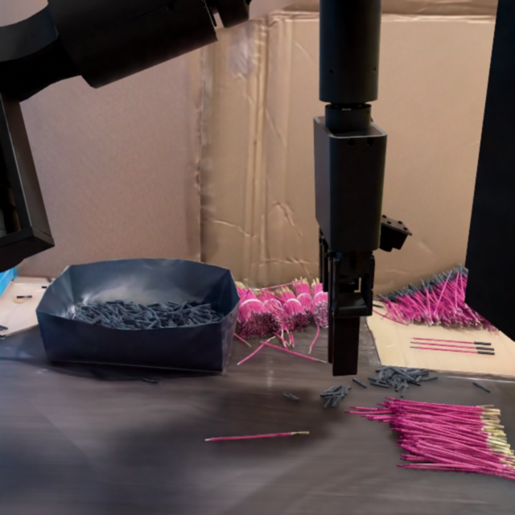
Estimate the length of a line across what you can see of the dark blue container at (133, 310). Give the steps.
Real span ≈ 22.8 cm
Endpoints: (38, 304), (237, 318)
Apparent span = √((237 - 38)² + (318 - 304)²) = 199 px
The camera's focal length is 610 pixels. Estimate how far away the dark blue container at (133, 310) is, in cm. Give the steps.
Depth = focal length · real span / apparent span = 610 · 22.8 / 199 = 69.9 cm
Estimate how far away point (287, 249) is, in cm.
89.5
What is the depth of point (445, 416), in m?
0.538
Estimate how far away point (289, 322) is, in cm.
77.6
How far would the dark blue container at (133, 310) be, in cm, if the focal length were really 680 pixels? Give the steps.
Depth = focal length · real span / apparent span = 680 · 22.8 / 199 = 77.9 cm
